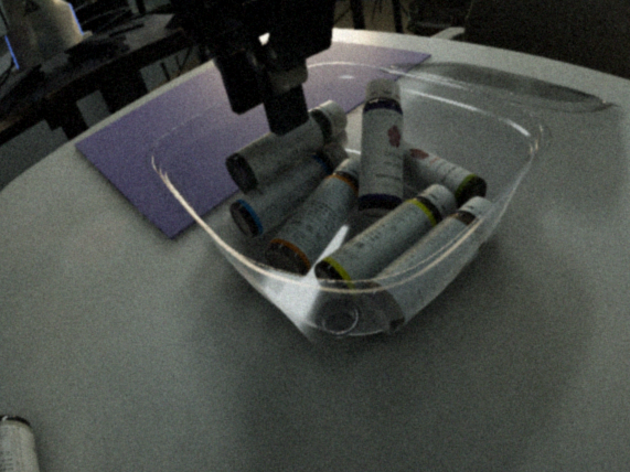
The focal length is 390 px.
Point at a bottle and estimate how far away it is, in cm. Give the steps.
Pixel: (285, 248)
Edge pixels: (296, 211), (333, 238)
Size in the image = √((333 - 296)² + (238 - 211)²) = 46 px
Real size ≈ 2.3 cm
Distance = focal length × real size / size in the image = 390 × 2.3 / 46 = 19.5 cm
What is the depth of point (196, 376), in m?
0.16
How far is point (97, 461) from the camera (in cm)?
13.2
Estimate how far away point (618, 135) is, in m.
0.22
